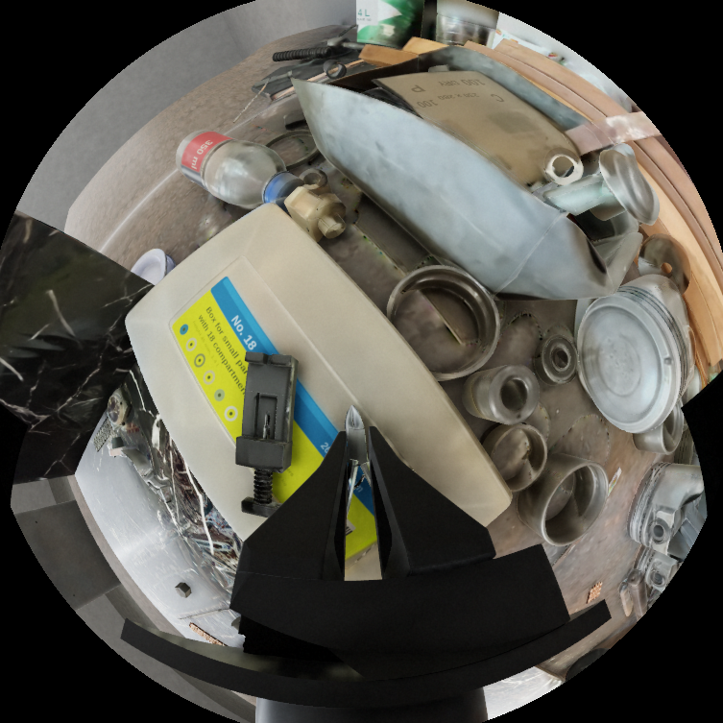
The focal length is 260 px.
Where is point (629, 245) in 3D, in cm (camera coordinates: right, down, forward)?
(16.2, -7.1, 8.6)

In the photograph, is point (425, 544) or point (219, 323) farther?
point (219, 323)

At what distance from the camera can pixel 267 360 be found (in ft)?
0.40

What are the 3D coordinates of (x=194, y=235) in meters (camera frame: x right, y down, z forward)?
(-0.173, -0.131, 0.210)

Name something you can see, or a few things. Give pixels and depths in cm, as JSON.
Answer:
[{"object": "plastic bottle", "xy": [210, 170], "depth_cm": 16.0}, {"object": "wide steel ring", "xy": [486, 326], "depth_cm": 16.1}]

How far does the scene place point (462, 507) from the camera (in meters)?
0.12

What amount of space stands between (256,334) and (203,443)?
2.80 inches

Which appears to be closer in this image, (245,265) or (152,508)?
(245,265)

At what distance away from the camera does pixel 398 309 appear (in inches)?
7.20

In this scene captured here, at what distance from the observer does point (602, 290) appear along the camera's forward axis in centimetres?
9.1

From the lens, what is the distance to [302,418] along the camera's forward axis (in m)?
0.13

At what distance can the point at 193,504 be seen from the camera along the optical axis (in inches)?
6.86

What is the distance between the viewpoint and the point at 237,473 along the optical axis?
4.87 inches

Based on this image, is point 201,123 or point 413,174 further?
point 201,123

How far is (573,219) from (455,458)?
20.4 cm

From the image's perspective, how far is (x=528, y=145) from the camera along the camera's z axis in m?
0.12

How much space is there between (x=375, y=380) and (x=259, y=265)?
0.10m

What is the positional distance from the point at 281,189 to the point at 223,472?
19.7 cm
